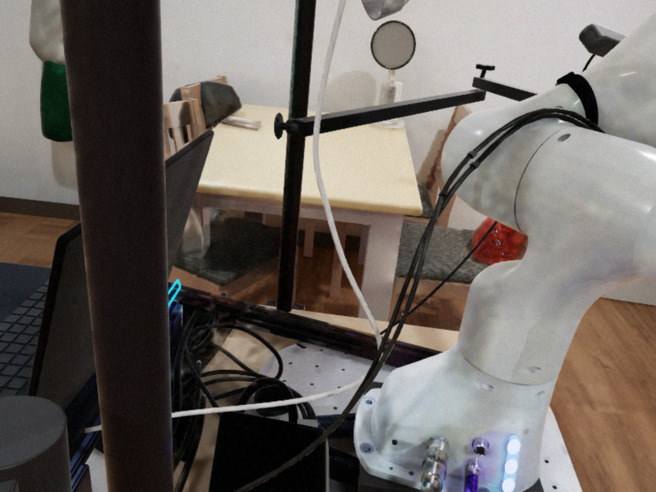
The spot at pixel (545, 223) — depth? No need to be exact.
~18 in
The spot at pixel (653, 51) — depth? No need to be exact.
~19 in
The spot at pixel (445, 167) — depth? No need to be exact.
~22 in
